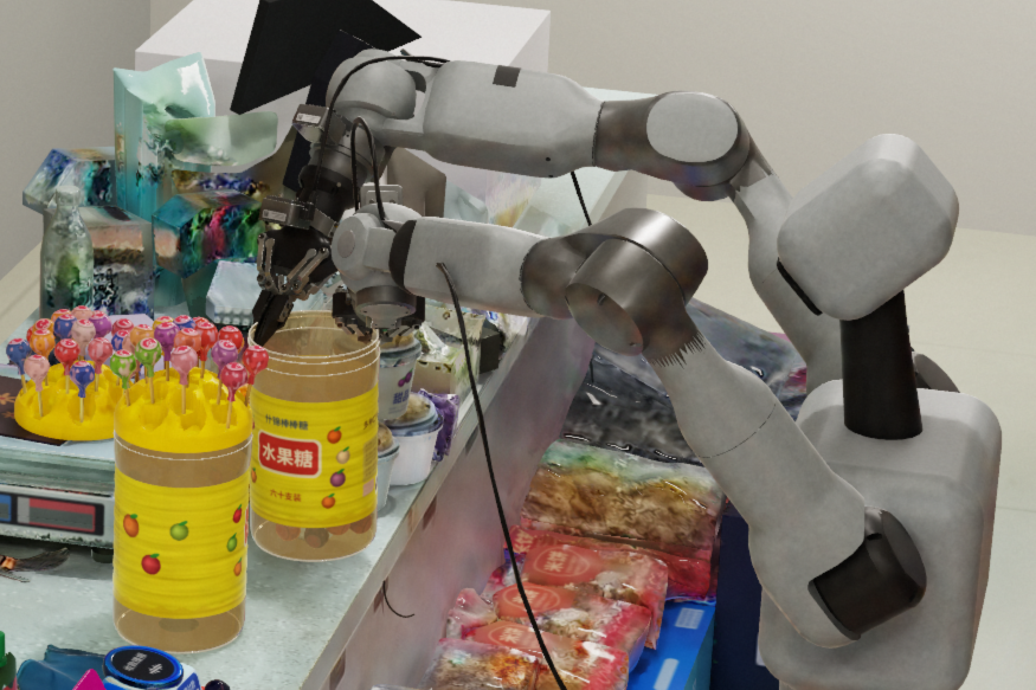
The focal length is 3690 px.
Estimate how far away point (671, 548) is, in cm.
463.9
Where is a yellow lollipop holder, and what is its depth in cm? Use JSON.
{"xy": [57, 413], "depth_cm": 382.8}
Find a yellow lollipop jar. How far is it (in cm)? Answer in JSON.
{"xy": [191, 567], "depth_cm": 359.0}
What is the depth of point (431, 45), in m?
4.837
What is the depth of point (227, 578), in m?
3.616
